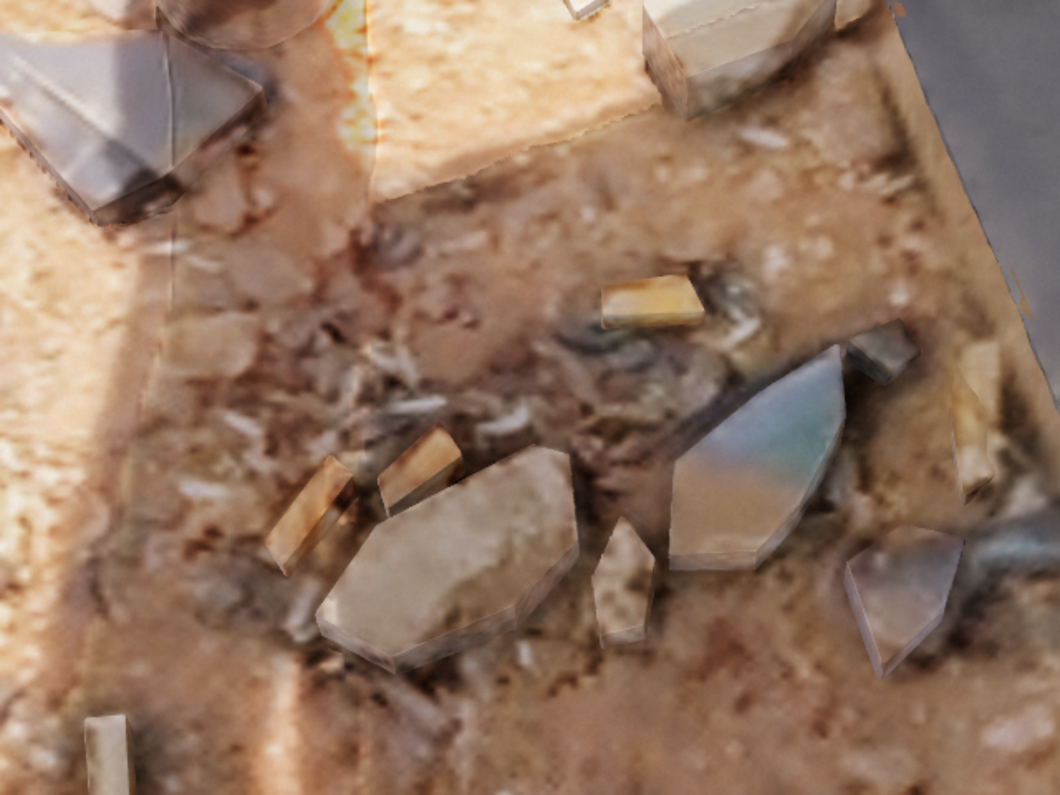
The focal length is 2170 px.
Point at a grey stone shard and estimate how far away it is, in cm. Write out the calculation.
Pixel: (183, 118)
Edges: (41, 164), (171, 34)
Size in pixels = sqrt((171 - 41)^2 + (164 - 34)^2) = 184 px
Actual size ≈ 4.6 cm
Depth = focal length * actual size / size in pixels = 2170 * 4.6 / 184 = 54.2 cm
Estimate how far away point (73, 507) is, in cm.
46.3
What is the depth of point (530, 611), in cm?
45.6
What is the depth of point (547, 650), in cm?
45.2
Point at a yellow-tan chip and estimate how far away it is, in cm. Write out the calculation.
Pixel: (633, 297)
Edges: (601, 303), (698, 298)
Size in pixels = sqrt((698 - 601)^2 + (303 - 298)^2) = 97 px
Actual size ≈ 2.2 cm
Depth = focal length * actual size / size in pixels = 2170 * 2.2 / 97 = 49.2 cm
